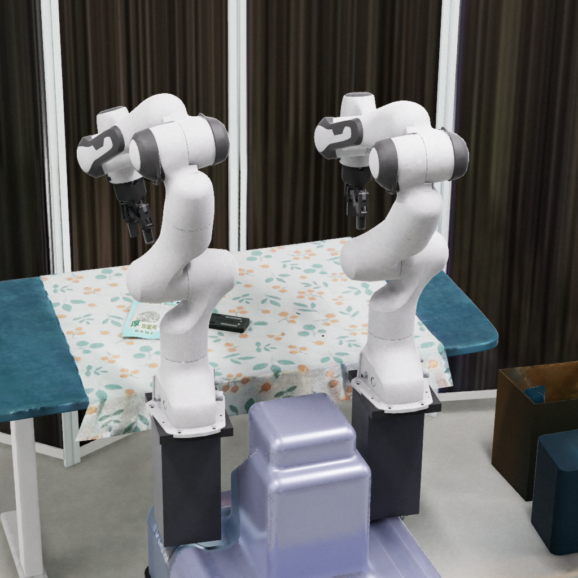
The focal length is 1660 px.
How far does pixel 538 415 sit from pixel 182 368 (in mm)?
1373

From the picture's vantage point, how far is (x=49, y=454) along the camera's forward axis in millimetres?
5026

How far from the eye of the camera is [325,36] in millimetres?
4872

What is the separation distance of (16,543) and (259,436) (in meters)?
1.123

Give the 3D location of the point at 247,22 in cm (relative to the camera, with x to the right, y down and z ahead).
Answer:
(-12.3, -78.8, 490.3)

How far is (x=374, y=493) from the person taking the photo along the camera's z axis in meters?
4.053

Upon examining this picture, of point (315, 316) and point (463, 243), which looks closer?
point (315, 316)

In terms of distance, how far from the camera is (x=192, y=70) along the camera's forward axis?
4.862 metres

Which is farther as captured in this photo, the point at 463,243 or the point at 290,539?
the point at 463,243

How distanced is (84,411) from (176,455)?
46.94 inches

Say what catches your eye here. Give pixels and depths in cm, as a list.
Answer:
- black folded stand (235, 324): 426.2 cm

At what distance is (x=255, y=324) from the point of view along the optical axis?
4293mm

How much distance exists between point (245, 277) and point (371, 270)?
2.662 feet

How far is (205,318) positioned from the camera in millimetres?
3761

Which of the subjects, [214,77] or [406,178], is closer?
[406,178]

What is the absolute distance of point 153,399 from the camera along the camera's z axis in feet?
12.740

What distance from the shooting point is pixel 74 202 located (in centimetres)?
470.8

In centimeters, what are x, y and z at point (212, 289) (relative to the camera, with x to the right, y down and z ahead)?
(-17.2, 0.2, 372.5)
